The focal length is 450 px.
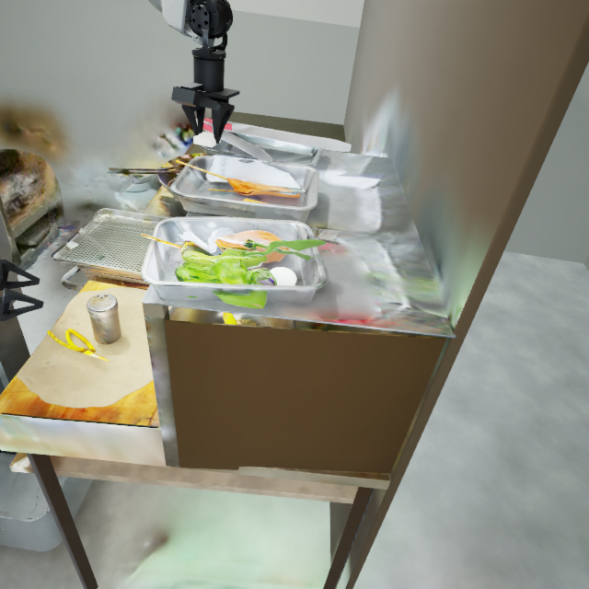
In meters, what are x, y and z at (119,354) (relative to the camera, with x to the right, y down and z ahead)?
(-0.413, 0.142, 1.063)

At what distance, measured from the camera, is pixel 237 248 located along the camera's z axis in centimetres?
72.0

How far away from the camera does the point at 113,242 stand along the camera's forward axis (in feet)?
4.495

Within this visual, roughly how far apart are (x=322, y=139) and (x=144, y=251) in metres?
0.622

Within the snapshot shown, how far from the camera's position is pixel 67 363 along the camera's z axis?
3.358ft

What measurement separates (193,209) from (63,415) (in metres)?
0.497

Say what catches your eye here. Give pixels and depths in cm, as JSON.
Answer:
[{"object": "pak choi", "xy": [190, 256], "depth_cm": 69.5}, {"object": "yellow handled scissors", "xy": [86, 342], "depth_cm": 106.8}]

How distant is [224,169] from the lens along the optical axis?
97.5 centimetres

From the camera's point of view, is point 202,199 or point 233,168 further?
point 233,168

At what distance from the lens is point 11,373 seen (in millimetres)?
1230

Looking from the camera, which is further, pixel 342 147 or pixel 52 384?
pixel 342 147

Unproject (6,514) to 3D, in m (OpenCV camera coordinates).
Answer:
(-0.812, 0.622, 1.273)

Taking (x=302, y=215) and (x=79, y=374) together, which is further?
(x=79, y=374)

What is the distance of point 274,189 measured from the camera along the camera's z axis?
949 millimetres

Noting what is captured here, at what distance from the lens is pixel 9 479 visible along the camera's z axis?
4.445 feet

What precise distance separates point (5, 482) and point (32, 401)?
0.619 m

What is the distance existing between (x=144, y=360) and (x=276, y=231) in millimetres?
492

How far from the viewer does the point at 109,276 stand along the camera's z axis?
1272 millimetres
